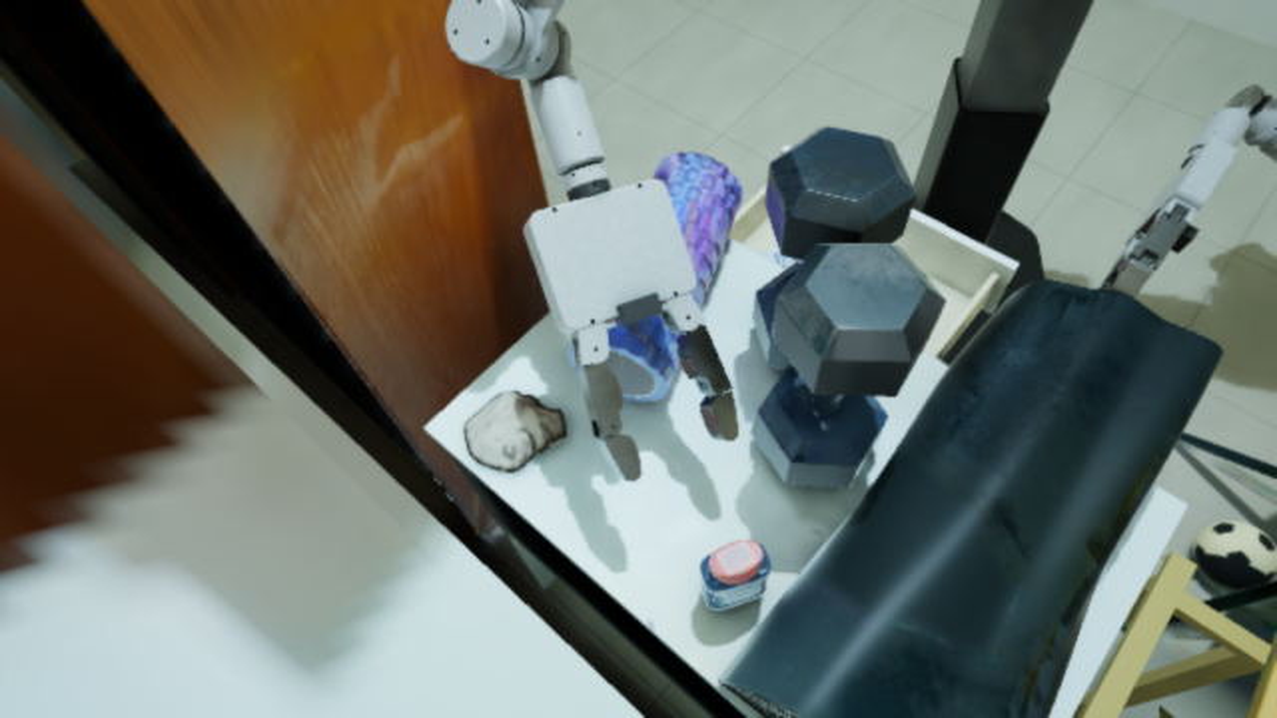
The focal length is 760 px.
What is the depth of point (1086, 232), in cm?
206.9
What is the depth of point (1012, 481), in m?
0.772
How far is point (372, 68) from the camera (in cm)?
85.5
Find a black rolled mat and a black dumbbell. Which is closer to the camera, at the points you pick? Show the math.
Black rolled mat: pixel (938, 559), depth ≈ 73.8 cm
Black dumbbell: pixel (825, 431), depth ≈ 85.5 cm
Depths: 73.8 < 85.5
Answer: black rolled mat
